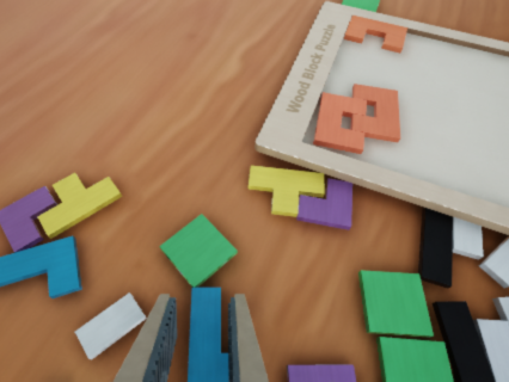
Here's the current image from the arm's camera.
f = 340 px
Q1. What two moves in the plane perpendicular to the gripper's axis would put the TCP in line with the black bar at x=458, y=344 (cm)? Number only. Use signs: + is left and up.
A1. (-11.8, -1.7)

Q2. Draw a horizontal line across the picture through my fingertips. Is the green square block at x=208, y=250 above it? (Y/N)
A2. Y

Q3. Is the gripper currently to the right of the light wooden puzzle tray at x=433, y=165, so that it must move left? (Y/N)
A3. N

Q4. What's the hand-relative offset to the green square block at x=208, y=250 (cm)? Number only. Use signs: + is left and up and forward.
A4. (-0.1, 1.7, 3.7)

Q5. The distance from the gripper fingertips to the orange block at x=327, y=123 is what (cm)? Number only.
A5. 14.3

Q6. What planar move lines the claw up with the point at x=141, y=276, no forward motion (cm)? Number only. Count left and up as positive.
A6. (3.4, 0.4)

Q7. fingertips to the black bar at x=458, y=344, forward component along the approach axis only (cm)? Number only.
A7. 0.6

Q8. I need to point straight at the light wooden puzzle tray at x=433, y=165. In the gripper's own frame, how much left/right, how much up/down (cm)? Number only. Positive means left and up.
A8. (-13.7, 5.8)

